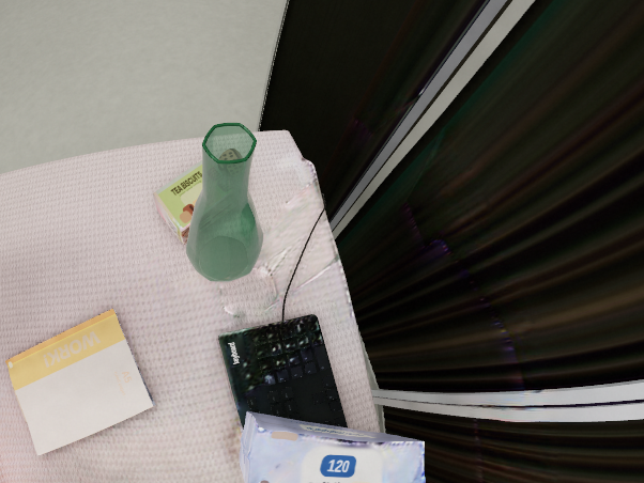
Looking at this photo, is the green translucent container at (227, 171) or the notebook at (98, 378) farther from where the picture was taken? -> the notebook
What distance is the black keyboard at (267, 378) from the camera at, in cm? -> 41.7 cm
If I'm looking through this camera, how far away is pixel (42, 176), in cm? -> 43.1 cm
